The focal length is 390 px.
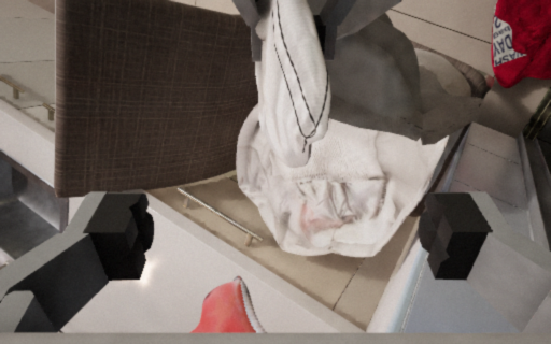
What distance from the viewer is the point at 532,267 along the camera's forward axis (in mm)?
85

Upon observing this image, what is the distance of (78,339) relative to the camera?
0.204ft

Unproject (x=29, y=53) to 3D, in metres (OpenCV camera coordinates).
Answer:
(-0.828, -0.400, 1.323)

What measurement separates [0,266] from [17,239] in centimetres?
9.0

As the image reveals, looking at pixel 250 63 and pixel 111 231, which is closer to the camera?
pixel 111 231

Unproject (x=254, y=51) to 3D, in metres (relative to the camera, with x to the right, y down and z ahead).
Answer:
(-0.010, -0.056, 0.183)

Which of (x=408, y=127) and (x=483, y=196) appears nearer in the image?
(x=483, y=196)

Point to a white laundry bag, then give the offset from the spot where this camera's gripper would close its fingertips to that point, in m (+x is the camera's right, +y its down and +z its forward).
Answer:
(443, 149), offset (0.238, -0.042, 0.450)

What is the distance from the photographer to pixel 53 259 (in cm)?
8.5

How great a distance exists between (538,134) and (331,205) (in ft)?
2.629

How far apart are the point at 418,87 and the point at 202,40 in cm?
48.9

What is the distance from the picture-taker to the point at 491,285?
96mm

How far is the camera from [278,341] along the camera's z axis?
0.062 meters

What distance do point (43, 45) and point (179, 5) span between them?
3.419 ft

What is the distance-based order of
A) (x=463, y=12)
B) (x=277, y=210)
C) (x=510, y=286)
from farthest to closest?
(x=463, y=12)
(x=277, y=210)
(x=510, y=286)

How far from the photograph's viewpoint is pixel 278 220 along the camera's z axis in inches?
31.49

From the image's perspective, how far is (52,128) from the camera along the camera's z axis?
95.0 centimetres

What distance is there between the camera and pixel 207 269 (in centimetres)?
73.2
